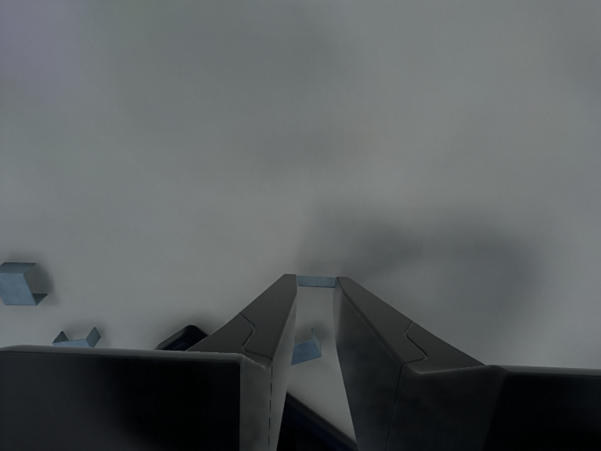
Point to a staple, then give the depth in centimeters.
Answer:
[318,283], 10.7 centimeters

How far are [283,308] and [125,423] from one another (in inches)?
1.75

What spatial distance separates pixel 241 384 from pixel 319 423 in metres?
0.124

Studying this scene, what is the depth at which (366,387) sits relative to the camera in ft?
0.245

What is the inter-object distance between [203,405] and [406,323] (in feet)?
0.165

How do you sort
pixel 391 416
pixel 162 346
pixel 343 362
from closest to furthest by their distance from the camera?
pixel 391 416, pixel 343 362, pixel 162 346

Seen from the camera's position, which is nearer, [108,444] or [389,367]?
[108,444]

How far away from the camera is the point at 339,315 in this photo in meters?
0.097

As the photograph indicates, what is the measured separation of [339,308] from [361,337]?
20mm

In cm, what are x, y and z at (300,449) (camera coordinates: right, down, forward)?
(0.0, 8.5, 13.3)

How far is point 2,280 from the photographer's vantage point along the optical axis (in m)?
0.108

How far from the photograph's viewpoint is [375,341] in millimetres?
70

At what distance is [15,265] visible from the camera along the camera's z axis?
0.361 ft

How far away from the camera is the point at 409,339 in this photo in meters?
0.068

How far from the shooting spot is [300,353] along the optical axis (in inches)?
4.82

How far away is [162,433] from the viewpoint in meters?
0.037

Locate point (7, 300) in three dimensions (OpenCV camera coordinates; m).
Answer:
(-0.093, 0.024, 0.111)

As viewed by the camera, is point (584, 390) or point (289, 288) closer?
point (584, 390)
